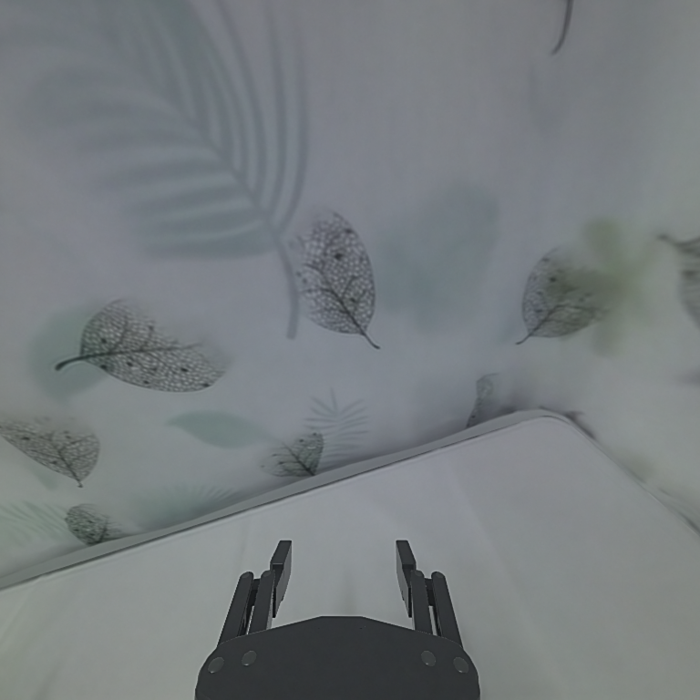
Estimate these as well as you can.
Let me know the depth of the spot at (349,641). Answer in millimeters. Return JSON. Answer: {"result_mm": 88}
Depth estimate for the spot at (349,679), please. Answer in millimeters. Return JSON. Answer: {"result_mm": 77}
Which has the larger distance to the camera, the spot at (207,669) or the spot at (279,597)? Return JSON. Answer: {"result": "spot at (279,597)"}
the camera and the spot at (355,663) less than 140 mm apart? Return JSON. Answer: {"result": true}
